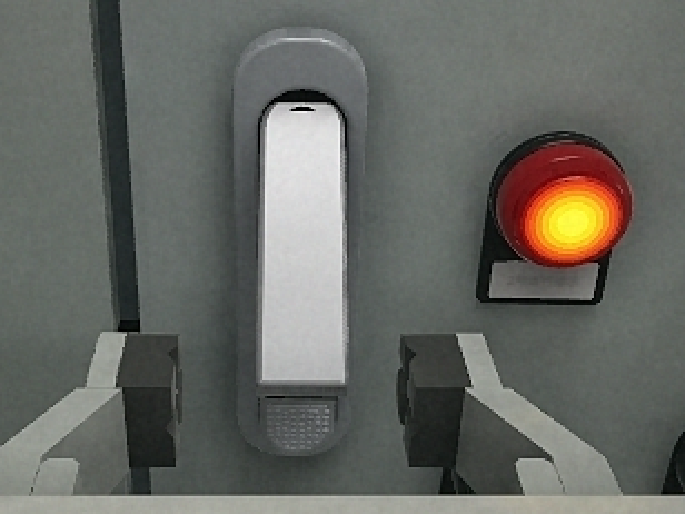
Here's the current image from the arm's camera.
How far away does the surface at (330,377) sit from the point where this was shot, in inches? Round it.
7 in
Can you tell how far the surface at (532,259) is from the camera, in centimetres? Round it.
22 cm
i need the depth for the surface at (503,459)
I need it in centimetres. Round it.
15 cm
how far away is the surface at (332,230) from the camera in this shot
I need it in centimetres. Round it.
19 cm
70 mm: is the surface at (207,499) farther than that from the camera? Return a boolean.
true
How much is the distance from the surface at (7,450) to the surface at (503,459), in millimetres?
77 mm
